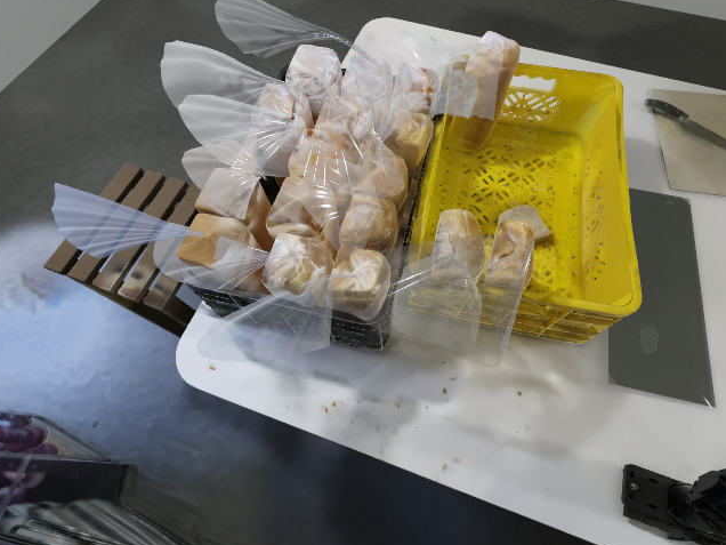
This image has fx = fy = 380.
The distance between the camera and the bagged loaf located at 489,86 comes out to 771 mm.
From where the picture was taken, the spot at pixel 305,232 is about 655 mm away.
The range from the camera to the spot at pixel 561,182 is 939 mm.
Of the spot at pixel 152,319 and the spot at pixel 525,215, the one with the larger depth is the spot at pixel 152,319.
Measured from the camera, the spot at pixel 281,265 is 605 mm away.
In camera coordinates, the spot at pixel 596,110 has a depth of 911 mm.
